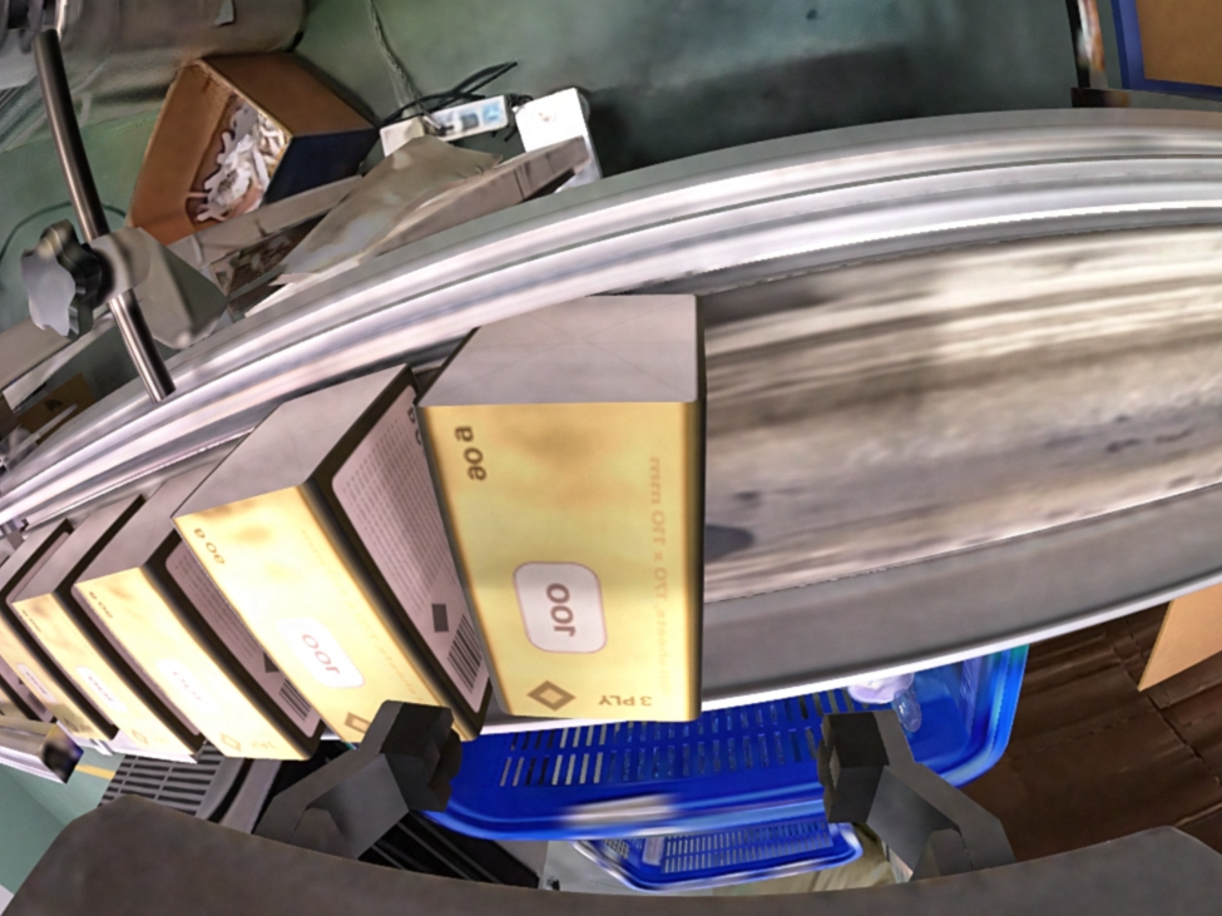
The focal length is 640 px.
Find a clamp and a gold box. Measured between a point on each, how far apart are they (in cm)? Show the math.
Clamp: at (69, 300), depth ≈ 13.6 cm
Gold box: at (602, 416), depth ≈ 14.0 cm
Offset across the image ≈ 19.4 cm
Depth offset = 14.0 - 13.6 = 0.4 cm
Distance = √(offset across the image² + depth offset²) = √(19.4² + 0.4²) = 19.4 cm
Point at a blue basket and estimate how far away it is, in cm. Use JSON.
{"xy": [520, 813], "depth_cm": 73.2}
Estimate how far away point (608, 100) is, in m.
0.896
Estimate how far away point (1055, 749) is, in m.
1.071
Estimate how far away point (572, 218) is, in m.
0.192
